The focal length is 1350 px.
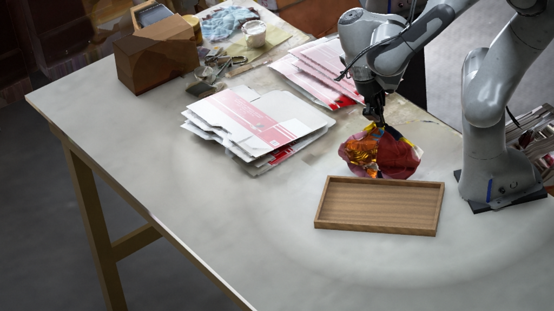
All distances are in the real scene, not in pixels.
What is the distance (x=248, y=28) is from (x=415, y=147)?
0.899 meters

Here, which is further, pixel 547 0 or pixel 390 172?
pixel 390 172

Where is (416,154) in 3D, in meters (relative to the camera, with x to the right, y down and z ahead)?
(0.370, -0.004, 3.596)

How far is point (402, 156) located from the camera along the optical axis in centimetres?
361.2

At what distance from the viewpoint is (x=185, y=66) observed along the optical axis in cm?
417.3

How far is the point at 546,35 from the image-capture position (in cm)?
322.3

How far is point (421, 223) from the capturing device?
11.572 ft

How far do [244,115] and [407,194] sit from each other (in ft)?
1.858

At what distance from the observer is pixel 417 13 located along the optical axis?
168.86 inches

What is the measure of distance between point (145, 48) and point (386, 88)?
3.039 ft

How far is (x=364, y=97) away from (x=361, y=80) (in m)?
0.061

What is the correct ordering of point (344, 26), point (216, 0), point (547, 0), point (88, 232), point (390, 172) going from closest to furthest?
point (547, 0) → point (344, 26) → point (390, 172) → point (88, 232) → point (216, 0)

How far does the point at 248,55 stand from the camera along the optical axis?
4226 mm

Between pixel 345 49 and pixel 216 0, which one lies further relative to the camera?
pixel 216 0

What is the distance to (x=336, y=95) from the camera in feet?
13.044

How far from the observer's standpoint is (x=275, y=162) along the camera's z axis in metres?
3.786

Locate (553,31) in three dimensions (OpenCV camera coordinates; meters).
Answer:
(0.660, -0.296, 3.224)
